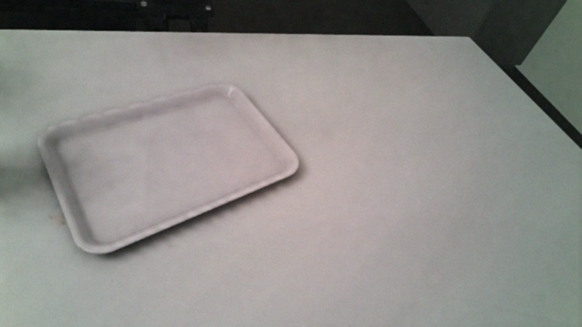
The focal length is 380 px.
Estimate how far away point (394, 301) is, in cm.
39.1
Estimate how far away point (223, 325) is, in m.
0.35
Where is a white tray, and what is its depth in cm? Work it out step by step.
Position in the image: (152, 168)
Edges: (57, 197), (265, 118)
Size in pixels = √((265 − 57)² + (197 − 118)²) = 222 px
True size ≈ 25.8 cm
Distance = focal length × true size ÷ size in pixels = 380 × 25.8 ÷ 222 = 44.2 cm
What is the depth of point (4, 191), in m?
0.40
